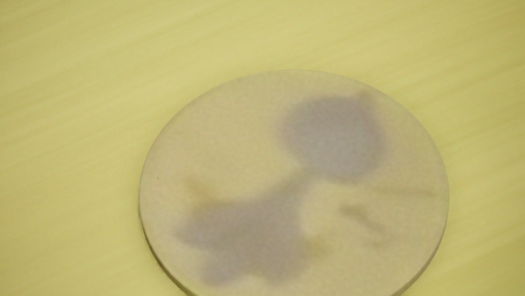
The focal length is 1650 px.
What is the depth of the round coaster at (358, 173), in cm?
47.5
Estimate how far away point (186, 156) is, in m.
0.481
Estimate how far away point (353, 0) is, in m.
0.523
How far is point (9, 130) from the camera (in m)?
0.494
